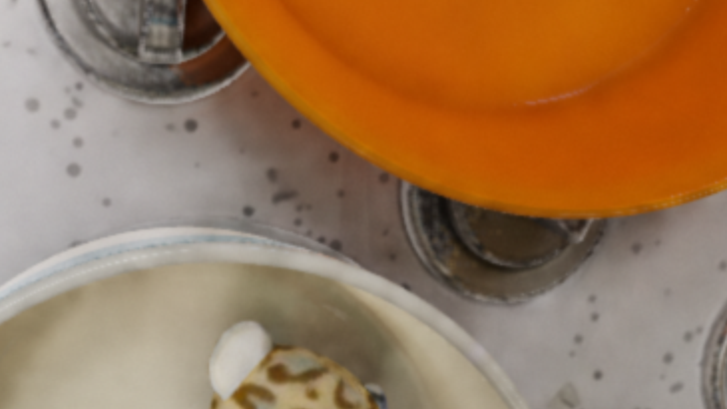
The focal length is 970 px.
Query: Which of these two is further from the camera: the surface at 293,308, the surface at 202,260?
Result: The surface at 293,308.
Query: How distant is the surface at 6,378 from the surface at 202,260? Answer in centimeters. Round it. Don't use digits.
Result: Seven centimetres.
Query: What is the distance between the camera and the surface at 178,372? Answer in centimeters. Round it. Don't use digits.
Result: Twenty centimetres.
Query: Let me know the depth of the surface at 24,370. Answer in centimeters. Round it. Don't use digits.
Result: Nineteen centimetres.
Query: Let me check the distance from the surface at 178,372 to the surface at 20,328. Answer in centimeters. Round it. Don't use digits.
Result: Three centimetres.
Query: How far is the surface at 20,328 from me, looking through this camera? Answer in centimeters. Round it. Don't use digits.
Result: Nineteen centimetres.
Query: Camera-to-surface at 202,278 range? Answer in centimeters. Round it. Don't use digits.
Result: Twenty centimetres.
